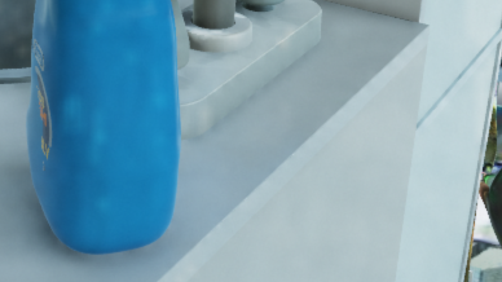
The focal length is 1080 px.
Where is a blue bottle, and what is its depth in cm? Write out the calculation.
Location: (117, 199)
Endpoints: (31, 95), (178, 95)
Size in pixels = 178 - 31 = 147 px
Physical size: about 5.2 cm
Distance = focal length * physical size / size in pixels = 1080 * 5.2 / 147 = 38.2 cm
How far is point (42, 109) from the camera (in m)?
0.357
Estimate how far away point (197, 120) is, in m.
0.451
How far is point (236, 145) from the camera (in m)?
0.450
